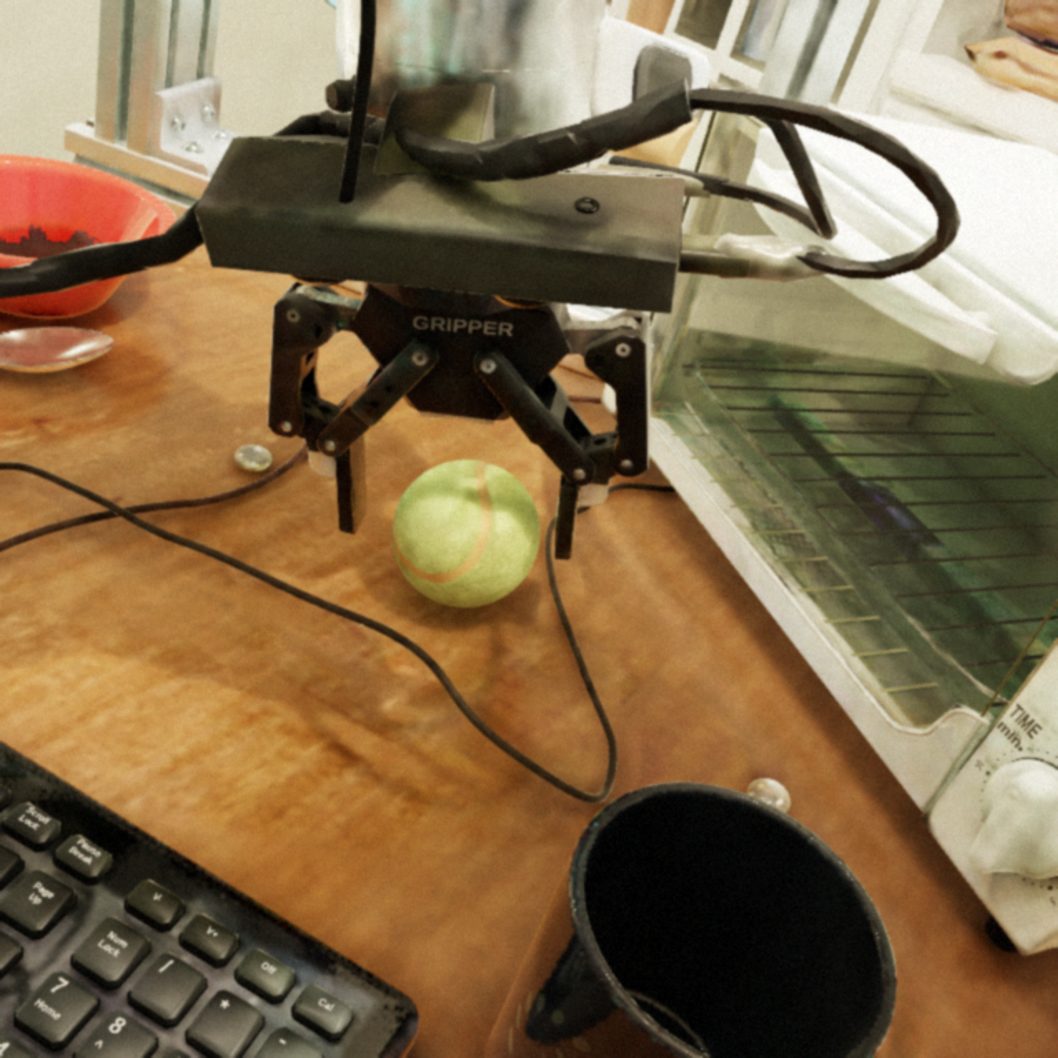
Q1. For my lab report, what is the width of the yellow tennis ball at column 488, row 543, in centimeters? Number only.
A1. 6.2

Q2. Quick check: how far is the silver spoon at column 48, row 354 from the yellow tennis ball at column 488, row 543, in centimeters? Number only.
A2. 26.8

